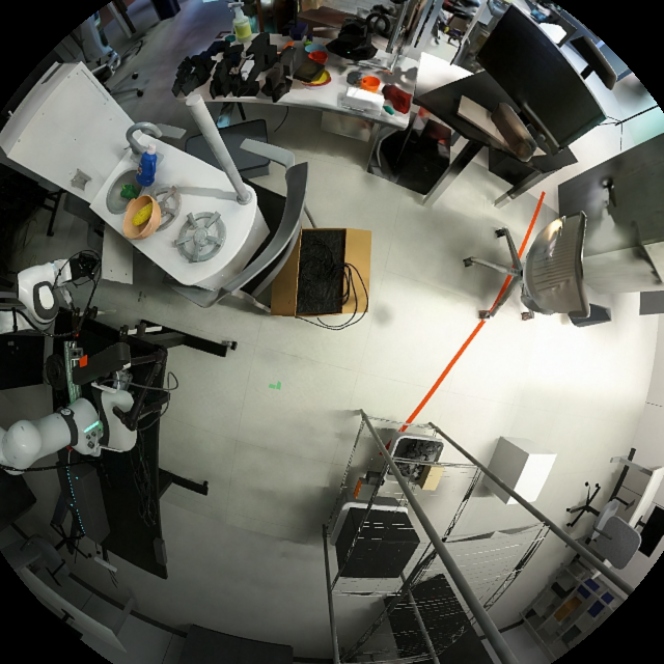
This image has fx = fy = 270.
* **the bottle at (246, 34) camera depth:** 0.78 m
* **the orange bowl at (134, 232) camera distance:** 0.56 m
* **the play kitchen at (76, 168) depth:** 0.44 m
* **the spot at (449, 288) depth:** 1.58 m
